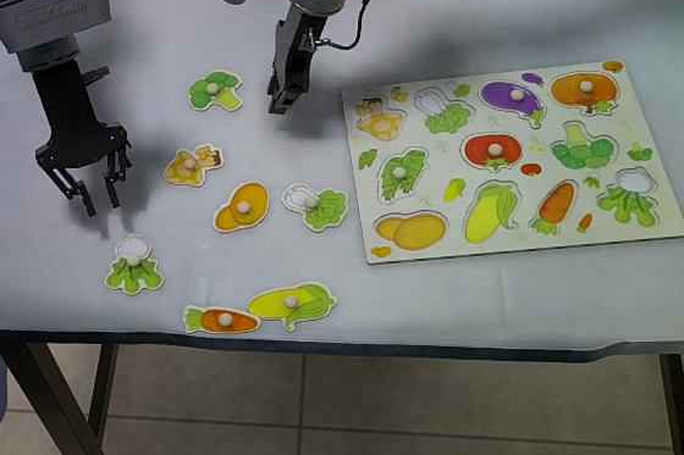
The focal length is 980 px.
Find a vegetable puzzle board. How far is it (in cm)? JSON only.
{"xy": [582, 203], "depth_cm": 95.0}
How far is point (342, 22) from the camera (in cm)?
111.8
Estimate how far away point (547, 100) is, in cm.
102.2
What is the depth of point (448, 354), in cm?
90.5
